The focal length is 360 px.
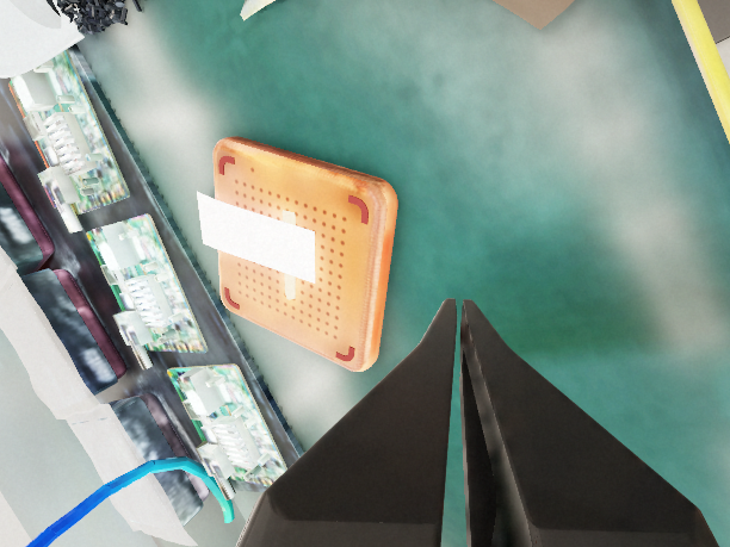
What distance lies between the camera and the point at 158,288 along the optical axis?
353mm

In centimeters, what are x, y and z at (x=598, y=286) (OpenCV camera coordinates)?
(10.9, 0.5, 14.6)

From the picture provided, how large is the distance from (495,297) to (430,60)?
0.400 ft

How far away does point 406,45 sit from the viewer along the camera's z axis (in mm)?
153

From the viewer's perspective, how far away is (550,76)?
122mm

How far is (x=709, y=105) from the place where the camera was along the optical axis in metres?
0.09

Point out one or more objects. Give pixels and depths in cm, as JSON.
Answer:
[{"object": "perforated cover", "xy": [331, 275], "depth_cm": 22.5}, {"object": "circuit board", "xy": [93, 181], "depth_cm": 34.2}]

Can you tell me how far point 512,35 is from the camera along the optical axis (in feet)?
0.41

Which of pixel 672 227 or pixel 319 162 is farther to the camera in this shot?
pixel 319 162

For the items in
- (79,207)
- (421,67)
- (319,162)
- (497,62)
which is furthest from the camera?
(79,207)

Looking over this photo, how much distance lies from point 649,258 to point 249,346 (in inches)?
11.24

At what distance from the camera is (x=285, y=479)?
4.7 centimetres

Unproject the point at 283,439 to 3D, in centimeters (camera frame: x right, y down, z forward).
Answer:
(-5.1, 12.2, 34.1)

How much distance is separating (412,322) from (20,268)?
0.42m

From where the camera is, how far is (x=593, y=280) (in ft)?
0.48

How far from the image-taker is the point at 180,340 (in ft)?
1.22

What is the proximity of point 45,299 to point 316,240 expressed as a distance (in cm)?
34.5

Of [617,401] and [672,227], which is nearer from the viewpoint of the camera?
[672,227]
